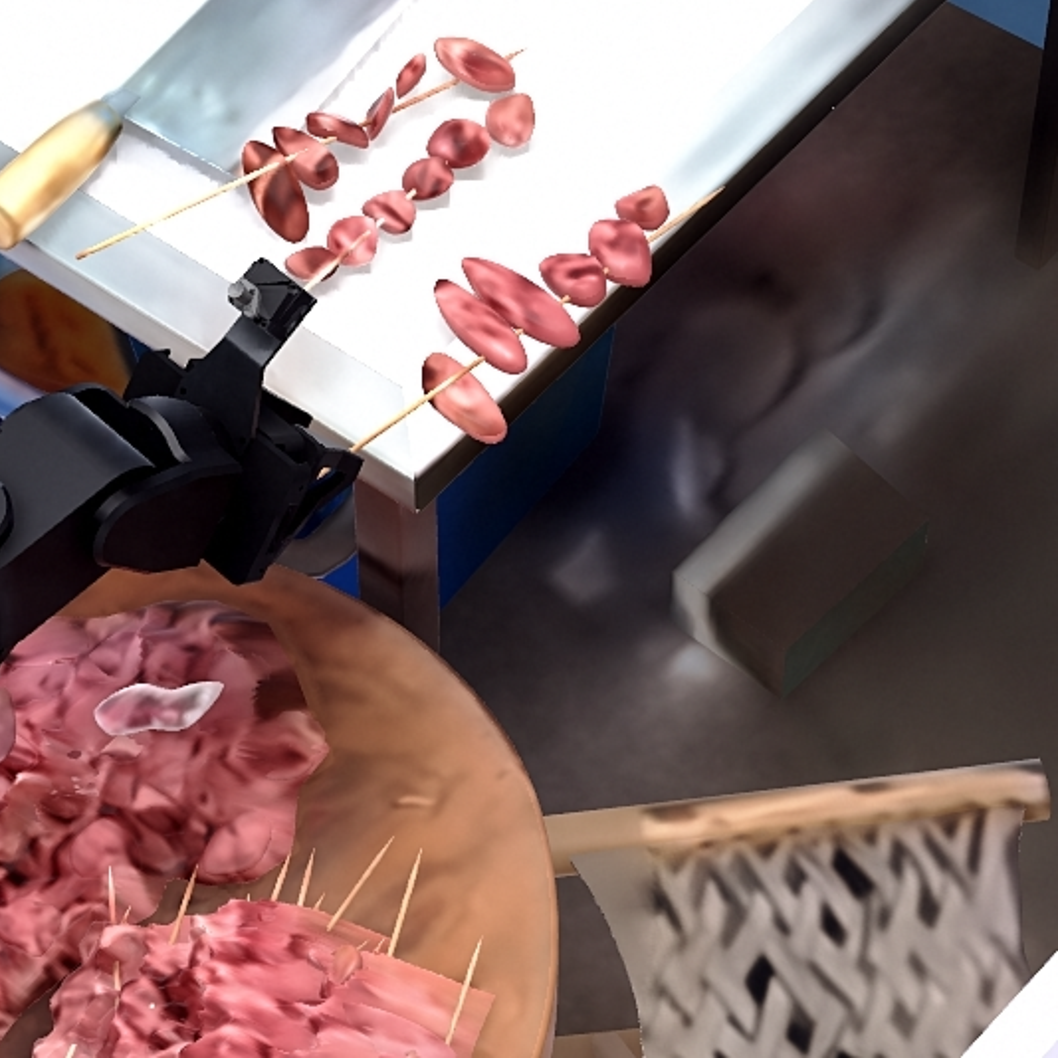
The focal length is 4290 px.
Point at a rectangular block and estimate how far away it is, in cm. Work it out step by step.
Pixel: (813, 508)
Opposite edges: (712, 651), (886, 481)
Size in the image = sqrt((886 - 712)^2 + (651 - 481)^2) = 243 px
Physical size: about 14.9 cm
Distance from the camera = focal length * physical size / size in the image = 4290 * 14.9 / 243 = 263.0 cm
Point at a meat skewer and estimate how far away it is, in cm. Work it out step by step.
Pixel: (502, 292)
Opposite edges: (469, 255), (567, 346)
Size in the image = sqrt((567 - 469)^2 + (346 - 255)^2) = 134 px
Physical size: about 6.7 cm
Distance from the camera = focal length * physical size / size in the image = 4290 * 6.7 / 134 = 214.5 cm
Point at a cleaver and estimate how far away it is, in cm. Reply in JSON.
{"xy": [193, 98], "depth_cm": 217.5}
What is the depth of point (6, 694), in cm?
206.9
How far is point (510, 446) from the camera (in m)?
2.57
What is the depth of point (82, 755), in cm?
206.6
